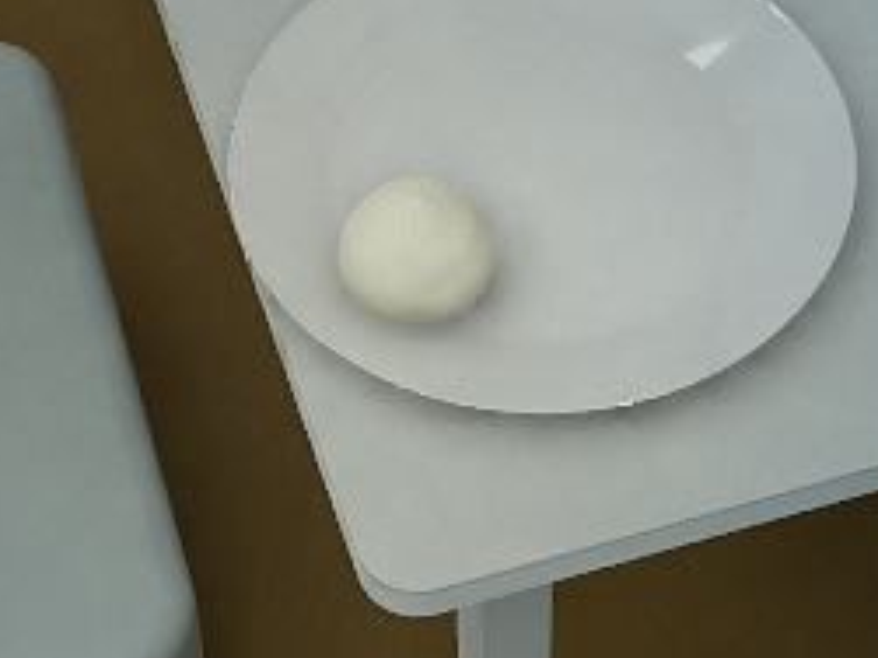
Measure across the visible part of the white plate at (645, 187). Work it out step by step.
Physical span ≈ 31.7 cm
Edges: (228, 168), (857, 168)
Span in the image = 857 - 228 = 629 px
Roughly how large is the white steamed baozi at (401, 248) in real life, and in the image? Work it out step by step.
Physical span ≈ 7.7 cm
Edges: (340, 248), (495, 248)
Span in the image = 495 - 340 = 155 px
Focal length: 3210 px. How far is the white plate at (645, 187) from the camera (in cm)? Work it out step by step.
Depth = focal length * physical span / span in the image = 3210 * 31.7 / 629 = 161.8 cm
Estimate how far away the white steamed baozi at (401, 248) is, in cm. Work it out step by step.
Depth = focal length * physical span / span in the image = 3210 * 7.7 / 155 = 159.5 cm
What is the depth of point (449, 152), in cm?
164.8
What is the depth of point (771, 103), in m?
1.65
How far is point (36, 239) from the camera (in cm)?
226.1
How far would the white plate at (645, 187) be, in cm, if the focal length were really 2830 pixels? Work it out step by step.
Depth = focal length * physical span / span in the image = 2830 * 31.7 / 629 = 142.6 cm
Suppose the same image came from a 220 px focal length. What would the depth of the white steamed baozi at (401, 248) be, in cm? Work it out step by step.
Depth = focal length * physical span / span in the image = 220 * 7.7 / 155 = 10.9 cm
